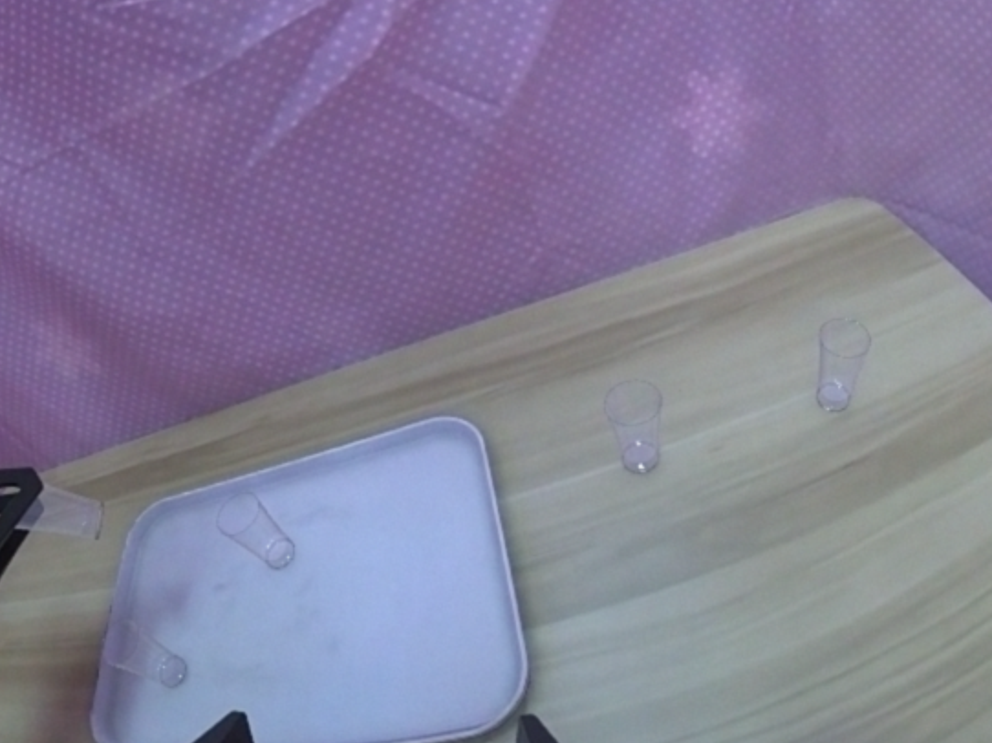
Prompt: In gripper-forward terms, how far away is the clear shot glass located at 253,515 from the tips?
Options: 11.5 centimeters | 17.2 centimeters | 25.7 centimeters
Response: 25.7 centimeters

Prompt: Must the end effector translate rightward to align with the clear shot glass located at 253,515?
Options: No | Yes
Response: No

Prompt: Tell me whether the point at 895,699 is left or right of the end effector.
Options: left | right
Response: right

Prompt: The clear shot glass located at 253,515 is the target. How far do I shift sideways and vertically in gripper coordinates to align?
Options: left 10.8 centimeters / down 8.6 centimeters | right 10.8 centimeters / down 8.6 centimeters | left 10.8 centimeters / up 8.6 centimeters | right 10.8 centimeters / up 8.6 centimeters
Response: left 10.8 centimeters / down 8.6 centimeters

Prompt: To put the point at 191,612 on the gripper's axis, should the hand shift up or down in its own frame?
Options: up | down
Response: down

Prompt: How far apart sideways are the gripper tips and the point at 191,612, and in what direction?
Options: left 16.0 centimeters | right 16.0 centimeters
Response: left 16.0 centimeters

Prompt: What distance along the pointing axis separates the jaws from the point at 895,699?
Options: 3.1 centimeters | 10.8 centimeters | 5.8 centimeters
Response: 5.8 centimeters

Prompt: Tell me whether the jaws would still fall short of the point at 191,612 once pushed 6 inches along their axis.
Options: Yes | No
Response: Yes

